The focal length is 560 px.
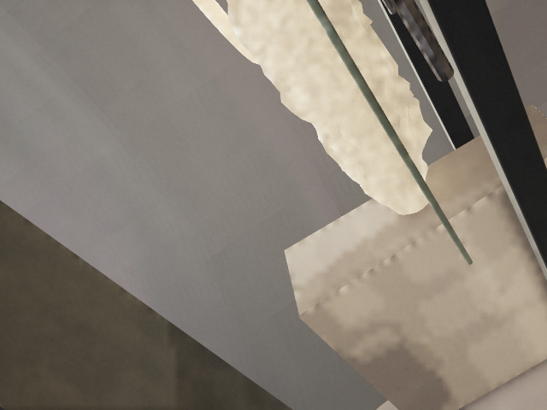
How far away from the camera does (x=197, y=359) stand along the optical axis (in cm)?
50.1

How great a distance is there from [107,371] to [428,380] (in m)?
0.396

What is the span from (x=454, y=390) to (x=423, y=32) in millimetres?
548

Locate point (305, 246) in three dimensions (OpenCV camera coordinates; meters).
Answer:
(0.033, 0.042, 0.569)

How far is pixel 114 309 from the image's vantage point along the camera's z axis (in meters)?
0.433

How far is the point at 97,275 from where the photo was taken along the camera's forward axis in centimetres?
43.6

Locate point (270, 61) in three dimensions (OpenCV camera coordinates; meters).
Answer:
(-0.002, -0.096, 0.375)

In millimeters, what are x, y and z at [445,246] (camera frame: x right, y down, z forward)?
(158, 38, 510)

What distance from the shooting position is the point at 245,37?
368 mm

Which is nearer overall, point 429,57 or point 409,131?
point 429,57

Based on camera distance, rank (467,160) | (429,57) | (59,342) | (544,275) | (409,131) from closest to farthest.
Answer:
(429,57), (59,342), (409,131), (467,160), (544,275)

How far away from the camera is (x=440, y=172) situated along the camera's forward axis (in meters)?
0.529

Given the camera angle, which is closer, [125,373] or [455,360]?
[125,373]

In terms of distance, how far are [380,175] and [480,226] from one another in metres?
0.121

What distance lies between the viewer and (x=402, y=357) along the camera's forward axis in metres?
0.600

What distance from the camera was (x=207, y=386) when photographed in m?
0.492

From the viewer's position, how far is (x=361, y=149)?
16.97 inches

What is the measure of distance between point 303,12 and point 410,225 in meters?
0.238

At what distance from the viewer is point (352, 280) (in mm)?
510

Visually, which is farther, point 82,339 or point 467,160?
point 467,160

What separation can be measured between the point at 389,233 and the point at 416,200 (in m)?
0.044

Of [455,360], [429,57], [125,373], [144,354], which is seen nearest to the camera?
[429,57]

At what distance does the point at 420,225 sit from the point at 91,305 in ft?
0.941
